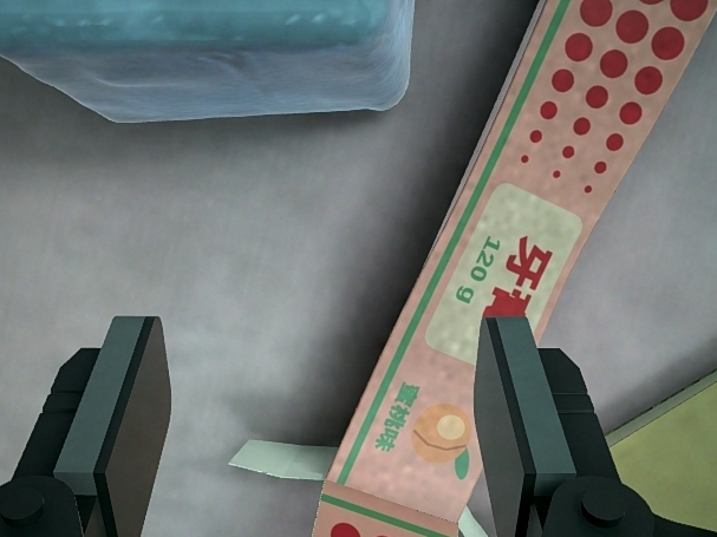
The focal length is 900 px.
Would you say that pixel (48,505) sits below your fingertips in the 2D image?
Yes.
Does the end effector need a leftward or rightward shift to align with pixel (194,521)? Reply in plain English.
I'm going with left.
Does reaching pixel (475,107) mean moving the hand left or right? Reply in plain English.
From what I can see, right.
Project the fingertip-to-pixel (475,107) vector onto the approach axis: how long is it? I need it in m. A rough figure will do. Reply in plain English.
Pixel (475,107) is 0.16 m ahead.
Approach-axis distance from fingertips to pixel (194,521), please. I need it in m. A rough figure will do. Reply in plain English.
0.10 m ahead.
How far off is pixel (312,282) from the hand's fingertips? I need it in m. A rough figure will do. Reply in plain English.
About 0.15 m from pixel (312,282).
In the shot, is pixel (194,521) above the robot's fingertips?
No.
